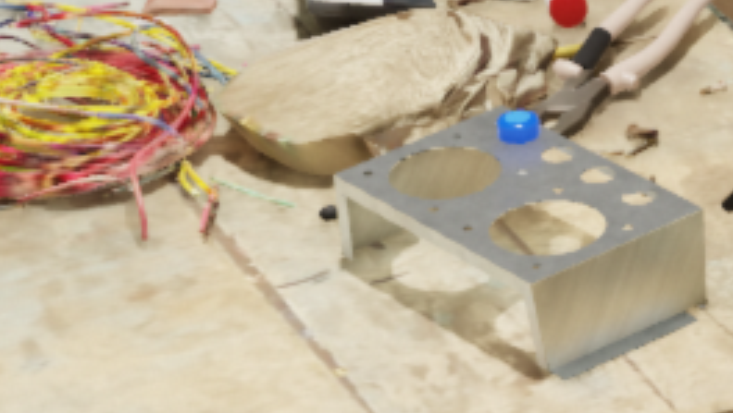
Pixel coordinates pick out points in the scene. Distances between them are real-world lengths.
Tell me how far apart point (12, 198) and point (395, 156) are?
290 millimetres

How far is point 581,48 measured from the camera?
124.24 inches

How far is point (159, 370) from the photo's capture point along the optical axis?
2.860 meters

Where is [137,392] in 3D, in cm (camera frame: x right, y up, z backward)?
(-14.0, -11.4, -283.9)

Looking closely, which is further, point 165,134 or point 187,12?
point 187,12

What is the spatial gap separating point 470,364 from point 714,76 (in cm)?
40.6

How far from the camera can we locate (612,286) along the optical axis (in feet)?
9.250

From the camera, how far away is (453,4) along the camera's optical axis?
128.92 inches

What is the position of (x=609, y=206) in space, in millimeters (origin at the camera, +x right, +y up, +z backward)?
(150, 0, -2861)

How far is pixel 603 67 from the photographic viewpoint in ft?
10.416

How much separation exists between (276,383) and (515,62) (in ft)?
1.294

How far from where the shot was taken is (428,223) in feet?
9.398

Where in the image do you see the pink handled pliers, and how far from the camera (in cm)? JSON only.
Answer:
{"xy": [581, 81], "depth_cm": 312.6}

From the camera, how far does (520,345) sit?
2.845m

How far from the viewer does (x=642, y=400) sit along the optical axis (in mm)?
2771

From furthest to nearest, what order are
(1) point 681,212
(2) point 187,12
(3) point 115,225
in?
(2) point 187,12 → (3) point 115,225 → (1) point 681,212

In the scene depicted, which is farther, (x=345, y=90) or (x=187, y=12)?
(x=187, y=12)

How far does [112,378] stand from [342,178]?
201 millimetres
